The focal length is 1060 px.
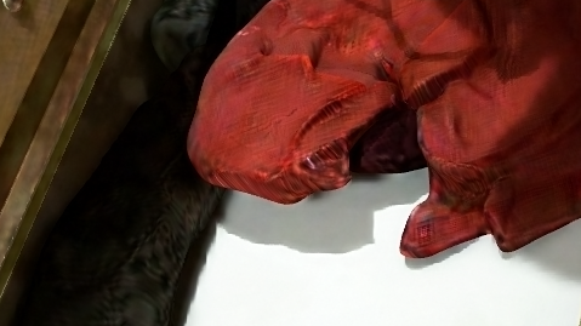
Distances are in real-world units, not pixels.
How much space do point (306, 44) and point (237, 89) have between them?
0.063 metres

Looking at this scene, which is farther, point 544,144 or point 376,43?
point 376,43

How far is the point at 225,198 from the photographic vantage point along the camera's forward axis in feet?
2.911

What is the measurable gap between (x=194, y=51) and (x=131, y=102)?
2.58 inches

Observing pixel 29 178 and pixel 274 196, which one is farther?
pixel 274 196

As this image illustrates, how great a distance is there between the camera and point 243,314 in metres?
0.818

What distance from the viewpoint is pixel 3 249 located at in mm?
699

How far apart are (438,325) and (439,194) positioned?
0.310 feet

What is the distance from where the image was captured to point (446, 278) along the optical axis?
75.6 centimetres

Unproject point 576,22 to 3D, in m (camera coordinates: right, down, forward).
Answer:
(0.207, -0.102, 0.771)

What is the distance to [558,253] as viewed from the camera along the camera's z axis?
28.64 inches

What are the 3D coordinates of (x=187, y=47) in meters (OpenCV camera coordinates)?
(-0.084, -0.094, 0.862)

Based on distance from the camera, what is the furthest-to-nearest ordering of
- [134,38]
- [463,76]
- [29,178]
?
[134,38], [463,76], [29,178]

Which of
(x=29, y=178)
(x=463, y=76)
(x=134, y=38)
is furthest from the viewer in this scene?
(x=134, y=38)

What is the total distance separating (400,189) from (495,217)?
10.2 centimetres

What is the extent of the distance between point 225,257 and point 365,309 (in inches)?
5.46

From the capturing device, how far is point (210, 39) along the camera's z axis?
86.3 centimetres

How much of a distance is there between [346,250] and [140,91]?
0.215m

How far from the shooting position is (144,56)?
868 millimetres

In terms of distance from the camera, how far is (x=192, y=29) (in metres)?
0.864

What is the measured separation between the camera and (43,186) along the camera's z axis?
2.566ft

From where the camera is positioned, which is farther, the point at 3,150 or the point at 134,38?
the point at 134,38

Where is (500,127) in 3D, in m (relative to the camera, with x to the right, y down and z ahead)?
(0.146, -0.025, 0.743)
